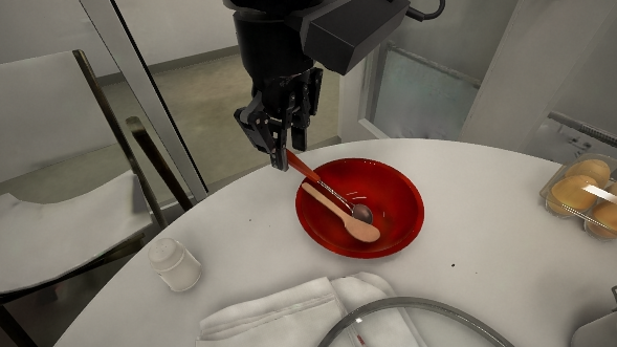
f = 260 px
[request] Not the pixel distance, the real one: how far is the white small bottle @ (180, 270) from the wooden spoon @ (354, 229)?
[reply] 216 mm
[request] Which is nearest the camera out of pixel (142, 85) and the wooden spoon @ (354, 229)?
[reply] the wooden spoon @ (354, 229)
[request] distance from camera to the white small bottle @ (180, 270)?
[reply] 298 mm
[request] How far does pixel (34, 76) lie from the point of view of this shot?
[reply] 749 mm
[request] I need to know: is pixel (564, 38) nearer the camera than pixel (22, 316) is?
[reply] yes
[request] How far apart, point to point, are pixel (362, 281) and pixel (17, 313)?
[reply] 1452 mm
